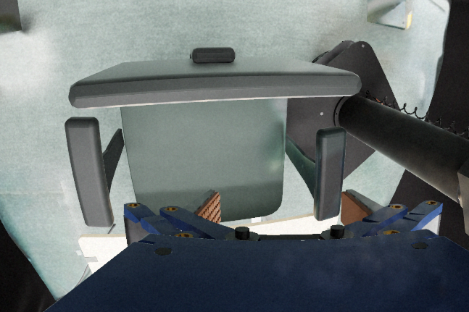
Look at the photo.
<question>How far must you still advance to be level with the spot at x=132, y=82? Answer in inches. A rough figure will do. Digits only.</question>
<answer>5</answer>
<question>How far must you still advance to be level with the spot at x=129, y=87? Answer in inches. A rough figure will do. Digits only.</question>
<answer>5</answer>
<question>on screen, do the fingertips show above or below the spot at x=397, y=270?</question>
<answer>above</answer>
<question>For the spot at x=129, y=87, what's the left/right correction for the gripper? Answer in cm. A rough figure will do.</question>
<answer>19 to the left</answer>
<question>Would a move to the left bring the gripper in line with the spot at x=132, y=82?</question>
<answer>yep</answer>
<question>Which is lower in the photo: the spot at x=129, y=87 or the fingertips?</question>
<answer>the fingertips</answer>
